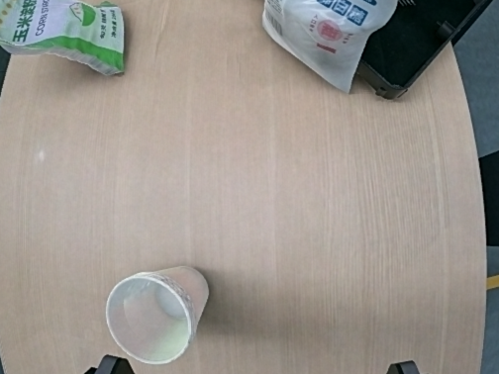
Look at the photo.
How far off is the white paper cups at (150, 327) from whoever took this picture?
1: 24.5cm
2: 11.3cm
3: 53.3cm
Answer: 1: 24.5cm
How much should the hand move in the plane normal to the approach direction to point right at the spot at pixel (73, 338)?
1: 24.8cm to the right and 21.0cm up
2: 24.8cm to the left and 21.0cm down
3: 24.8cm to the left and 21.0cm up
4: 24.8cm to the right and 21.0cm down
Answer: 2: 24.8cm to the left and 21.0cm down
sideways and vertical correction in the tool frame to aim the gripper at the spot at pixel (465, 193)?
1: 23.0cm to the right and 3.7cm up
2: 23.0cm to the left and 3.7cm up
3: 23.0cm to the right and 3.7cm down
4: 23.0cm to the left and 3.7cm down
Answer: 3: 23.0cm to the right and 3.7cm down
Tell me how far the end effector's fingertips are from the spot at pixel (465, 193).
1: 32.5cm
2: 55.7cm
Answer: 1: 32.5cm
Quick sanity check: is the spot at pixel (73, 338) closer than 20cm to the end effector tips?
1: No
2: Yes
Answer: 1: No
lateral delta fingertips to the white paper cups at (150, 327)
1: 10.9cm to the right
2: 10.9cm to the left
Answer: 2: 10.9cm to the left
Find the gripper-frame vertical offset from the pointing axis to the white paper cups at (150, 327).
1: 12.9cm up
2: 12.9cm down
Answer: 2: 12.9cm down
